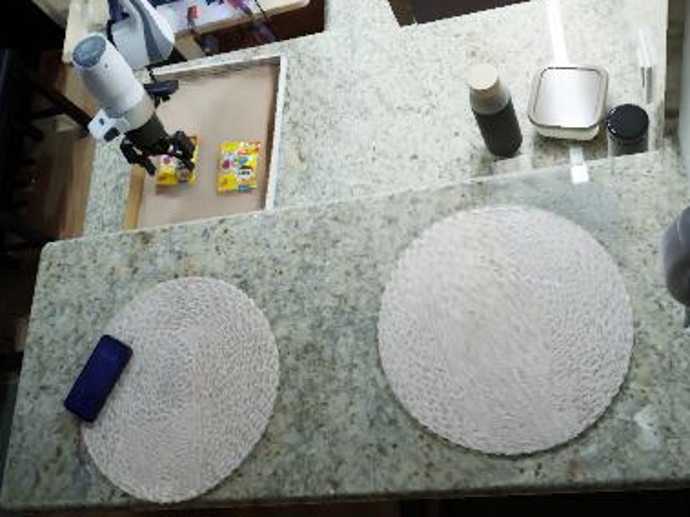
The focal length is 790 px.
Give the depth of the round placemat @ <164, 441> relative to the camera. 4.3ft
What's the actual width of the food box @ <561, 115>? 0.4ft
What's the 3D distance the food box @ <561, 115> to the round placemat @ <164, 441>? 2.9ft
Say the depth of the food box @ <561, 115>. 4.6ft
